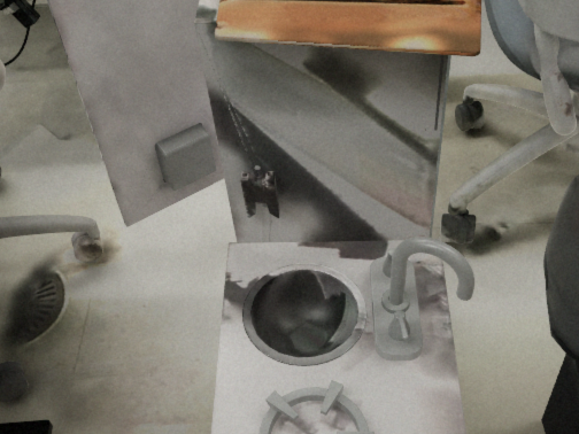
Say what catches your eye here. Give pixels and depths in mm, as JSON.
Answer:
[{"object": "office chair", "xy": [550, 35], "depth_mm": 1317}]

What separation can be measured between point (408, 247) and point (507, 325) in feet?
2.35

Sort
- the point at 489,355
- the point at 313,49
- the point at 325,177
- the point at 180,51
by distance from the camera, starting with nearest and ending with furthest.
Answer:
the point at 313,49, the point at 325,177, the point at 180,51, the point at 489,355

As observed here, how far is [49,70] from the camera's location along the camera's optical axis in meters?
2.22

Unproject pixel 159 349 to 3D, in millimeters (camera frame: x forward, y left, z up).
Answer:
(1546, 266, -270)

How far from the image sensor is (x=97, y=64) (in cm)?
104.9

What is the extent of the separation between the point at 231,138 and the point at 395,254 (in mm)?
252

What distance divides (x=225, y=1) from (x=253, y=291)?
0.40m

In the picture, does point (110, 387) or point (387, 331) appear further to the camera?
point (110, 387)

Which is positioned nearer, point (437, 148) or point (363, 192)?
point (437, 148)

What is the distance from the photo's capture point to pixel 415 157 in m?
0.97

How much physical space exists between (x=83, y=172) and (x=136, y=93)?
85.5cm

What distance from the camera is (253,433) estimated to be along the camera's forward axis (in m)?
0.91

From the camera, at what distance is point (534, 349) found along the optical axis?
148.3cm

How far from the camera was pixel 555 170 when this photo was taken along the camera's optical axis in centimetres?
180.0

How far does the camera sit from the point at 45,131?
203.4 centimetres

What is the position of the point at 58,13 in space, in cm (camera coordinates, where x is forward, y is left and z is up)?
(97.0, 29.6, 26.1)

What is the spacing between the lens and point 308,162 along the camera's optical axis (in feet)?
3.24
